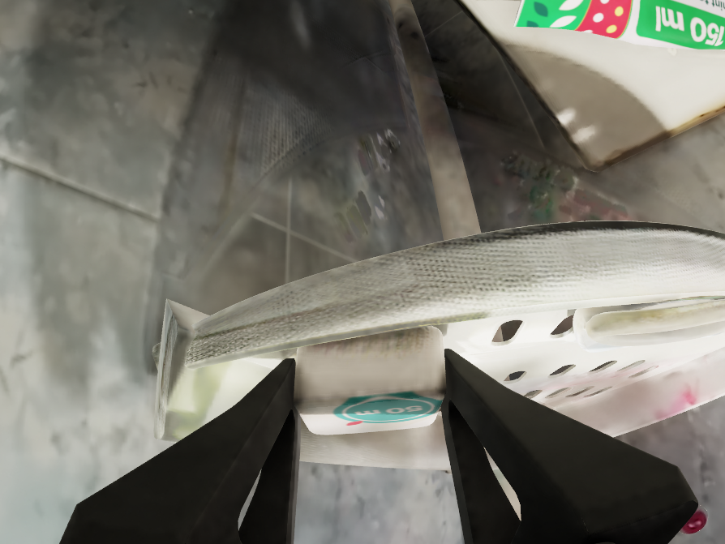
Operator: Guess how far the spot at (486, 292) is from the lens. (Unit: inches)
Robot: 3.6 inches
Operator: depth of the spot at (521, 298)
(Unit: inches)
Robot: 3.5 inches
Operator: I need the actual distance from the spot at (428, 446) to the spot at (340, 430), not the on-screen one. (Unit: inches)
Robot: 3.1 inches
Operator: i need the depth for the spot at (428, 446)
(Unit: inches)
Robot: 7.4 inches
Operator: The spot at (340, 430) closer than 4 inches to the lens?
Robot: no
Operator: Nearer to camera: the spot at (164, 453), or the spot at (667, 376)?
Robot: the spot at (164, 453)
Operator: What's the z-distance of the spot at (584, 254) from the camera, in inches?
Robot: 3.7 inches
